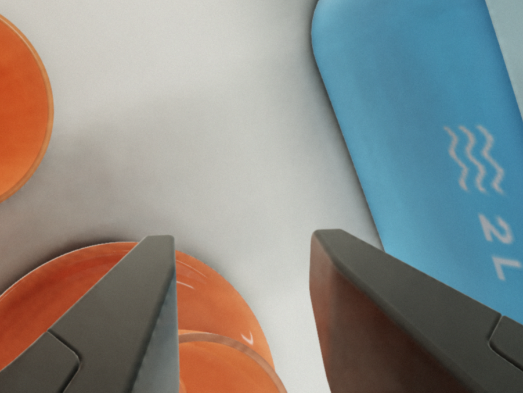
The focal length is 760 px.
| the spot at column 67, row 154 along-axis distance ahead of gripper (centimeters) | 9.6 |
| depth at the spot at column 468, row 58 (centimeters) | 18.4 |
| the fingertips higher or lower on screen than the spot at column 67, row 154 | lower |
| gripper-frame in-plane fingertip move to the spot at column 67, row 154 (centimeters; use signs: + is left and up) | 3.8, -2.0 |
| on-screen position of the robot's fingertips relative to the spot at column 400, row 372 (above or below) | above |
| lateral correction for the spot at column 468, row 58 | right |
